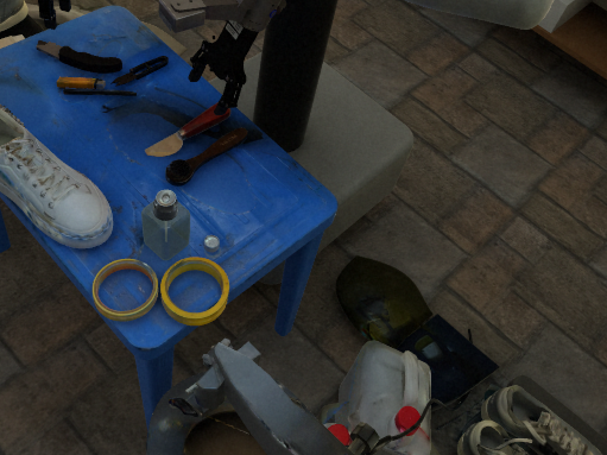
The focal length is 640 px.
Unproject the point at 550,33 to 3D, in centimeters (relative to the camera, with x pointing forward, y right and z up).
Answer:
(211.4, 82.9, 65.0)

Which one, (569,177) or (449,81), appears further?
(449,81)

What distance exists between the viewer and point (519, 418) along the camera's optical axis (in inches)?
55.32

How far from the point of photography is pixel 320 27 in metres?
1.200

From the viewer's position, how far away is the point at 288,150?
148.9 cm

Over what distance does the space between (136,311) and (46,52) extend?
0.563m

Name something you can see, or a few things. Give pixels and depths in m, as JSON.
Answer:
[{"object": "white sneaker", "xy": [76, 217], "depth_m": 0.939}, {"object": "yellow tape roll", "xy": [214, 311], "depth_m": 0.920}, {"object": "olive-yellow rounded shell", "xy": [390, 317], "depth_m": 1.519}]

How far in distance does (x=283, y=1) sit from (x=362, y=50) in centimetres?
130.5

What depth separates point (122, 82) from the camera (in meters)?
1.156

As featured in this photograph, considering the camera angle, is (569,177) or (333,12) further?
(569,177)

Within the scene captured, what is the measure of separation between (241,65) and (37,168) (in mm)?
336

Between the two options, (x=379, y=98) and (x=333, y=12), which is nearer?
(x=333, y=12)

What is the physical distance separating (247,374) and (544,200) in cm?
144.1

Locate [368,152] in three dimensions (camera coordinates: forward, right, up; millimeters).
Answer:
(1538, 158, 182)

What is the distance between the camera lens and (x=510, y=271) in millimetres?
1755

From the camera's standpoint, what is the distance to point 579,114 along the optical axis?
85.67 inches

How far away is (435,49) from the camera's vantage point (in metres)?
2.250

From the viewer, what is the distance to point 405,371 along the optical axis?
47.33 inches
